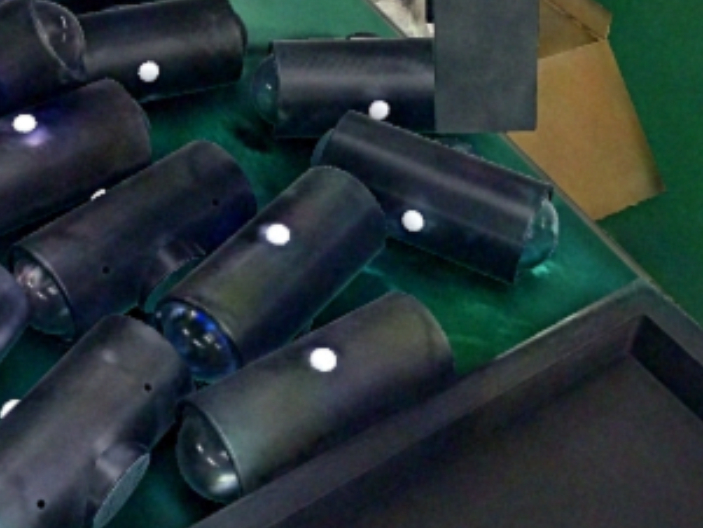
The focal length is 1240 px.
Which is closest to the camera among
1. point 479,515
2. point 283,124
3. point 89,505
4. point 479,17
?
point 479,17

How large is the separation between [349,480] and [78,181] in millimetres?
194

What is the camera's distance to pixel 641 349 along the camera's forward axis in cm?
53.5

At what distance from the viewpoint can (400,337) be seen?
18.96 inches

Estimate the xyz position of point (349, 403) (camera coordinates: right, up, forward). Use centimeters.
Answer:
(-0.1, -5.1, 46.6)

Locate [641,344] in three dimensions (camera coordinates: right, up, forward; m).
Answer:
(0.123, -0.034, 0.534)

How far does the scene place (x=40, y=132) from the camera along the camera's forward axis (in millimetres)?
543

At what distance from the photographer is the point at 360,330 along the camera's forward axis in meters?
0.481

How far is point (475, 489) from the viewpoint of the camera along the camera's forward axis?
48.7 centimetres

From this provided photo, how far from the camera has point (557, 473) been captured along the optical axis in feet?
1.629

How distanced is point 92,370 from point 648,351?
233 mm

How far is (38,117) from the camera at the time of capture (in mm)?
547

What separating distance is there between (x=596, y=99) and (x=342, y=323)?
0.961m

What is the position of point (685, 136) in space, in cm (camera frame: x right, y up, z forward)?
(48.1, 18.4, 179.3)

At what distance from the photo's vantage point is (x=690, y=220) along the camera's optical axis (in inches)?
65.83

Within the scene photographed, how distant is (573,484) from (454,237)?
12.2 centimetres

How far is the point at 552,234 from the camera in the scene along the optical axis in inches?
21.83

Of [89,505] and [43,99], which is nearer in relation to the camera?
[89,505]

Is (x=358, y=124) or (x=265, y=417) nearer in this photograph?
(x=265, y=417)

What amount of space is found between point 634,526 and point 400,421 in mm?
99

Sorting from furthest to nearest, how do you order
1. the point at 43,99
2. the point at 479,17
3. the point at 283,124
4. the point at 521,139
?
the point at 521,139 → the point at 283,124 → the point at 43,99 → the point at 479,17

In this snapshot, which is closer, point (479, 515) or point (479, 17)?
point (479, 17)

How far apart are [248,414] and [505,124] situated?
0.179 metres
